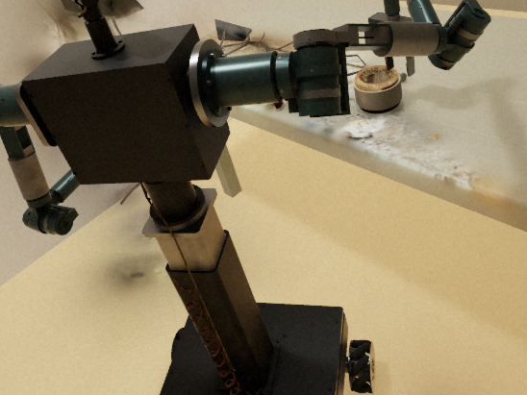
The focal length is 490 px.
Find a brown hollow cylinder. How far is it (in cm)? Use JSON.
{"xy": [380, 96], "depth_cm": 145.3}
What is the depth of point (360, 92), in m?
1.481
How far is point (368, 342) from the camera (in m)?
1.648
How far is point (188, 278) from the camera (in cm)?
121.3
